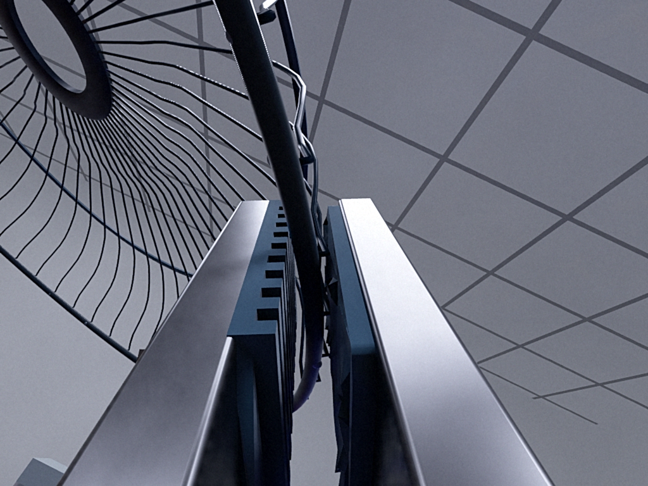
Tell me the distance between the camera and point column 71, row 1. In cm, please. No need to be exact. Digits only.
12
quick check: point column 293, row 73 or point column 262, row 367 closer to cam?
point column 262, row 367
Give me the depth of point column 43, row 472. In cm, please. No need to be exact. Digits only.
36
Find the distance between point column 235, row 261 and the camera. In cm, please. No need to be exact. Digits only.
5
